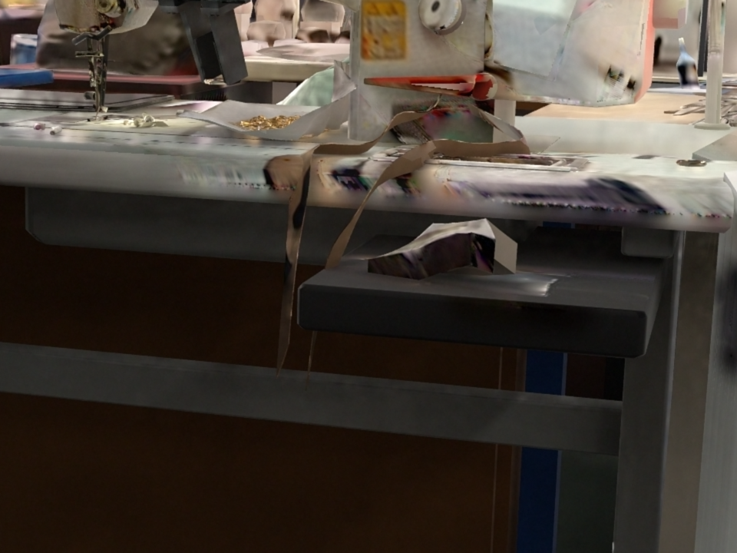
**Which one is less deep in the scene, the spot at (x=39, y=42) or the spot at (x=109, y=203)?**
It looks like the spot at (x=109, y=203) is nearer.

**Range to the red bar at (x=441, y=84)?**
I'd estimate 1.37 m.

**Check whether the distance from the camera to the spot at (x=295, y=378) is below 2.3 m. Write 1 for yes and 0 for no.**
1

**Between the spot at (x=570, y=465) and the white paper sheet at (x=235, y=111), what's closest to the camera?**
The white paper sheet at (x=235, y=111), I think.

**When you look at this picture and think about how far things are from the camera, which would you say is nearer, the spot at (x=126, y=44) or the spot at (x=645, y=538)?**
Pretty sure it's the spot at (x=645, y=538).

